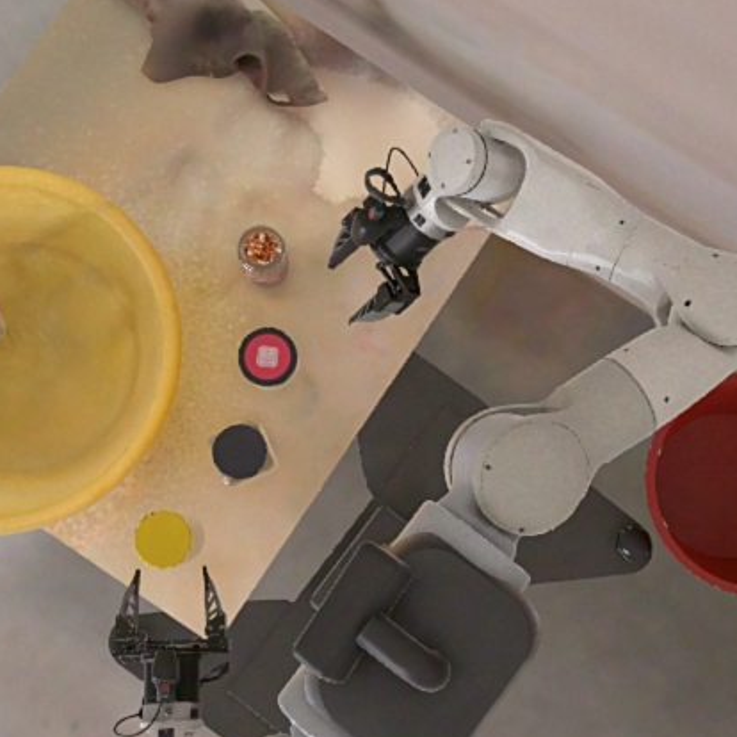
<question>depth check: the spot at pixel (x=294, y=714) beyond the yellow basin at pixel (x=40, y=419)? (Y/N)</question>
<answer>N.</answer>
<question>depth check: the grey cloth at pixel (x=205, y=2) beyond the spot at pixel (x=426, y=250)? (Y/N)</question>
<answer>Y.</answer>
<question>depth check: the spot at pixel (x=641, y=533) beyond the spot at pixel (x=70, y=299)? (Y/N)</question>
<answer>Y.</answer>
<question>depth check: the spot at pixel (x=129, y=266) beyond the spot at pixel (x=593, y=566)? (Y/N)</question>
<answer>N.</answer>
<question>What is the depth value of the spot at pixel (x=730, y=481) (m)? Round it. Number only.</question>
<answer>2.5</answer>
